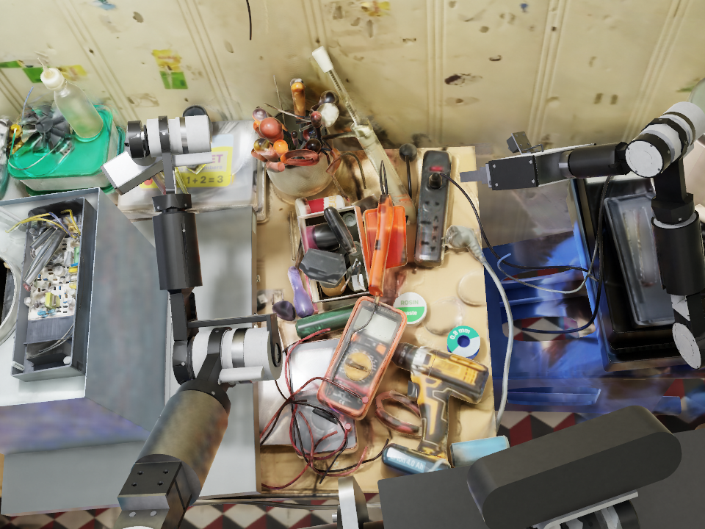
From where the picture was taken, the spot at pixel <537, 364> is about 5.5 feet away.
The black cooker located at <653, 356> sits 4.9 feet from the camera.
The straight-line distance between the orange digital multimeter located at <360, 363> and the black cooker located at <653, 356> is 1.9 feet.
The cordless drill located at <429, 368> and the spot at pixel <275, 178> sit about 1.5 feet from each other.
Measured in 3D, the distance from the spot at pixel <250, 129> to the spot at pixel <523, 498> is 3.6 feet.
The camera depth at the cordless drill located at <429, 368> is 4.4 feet.
The spot at pixel <93, 194> and the spot at pixel <537, 364> sit about 3.1 feet from each other.
A straight line from the spot at pixel <437, 264> to the spot at pixel <570, 241> would be 1.5 feet long.
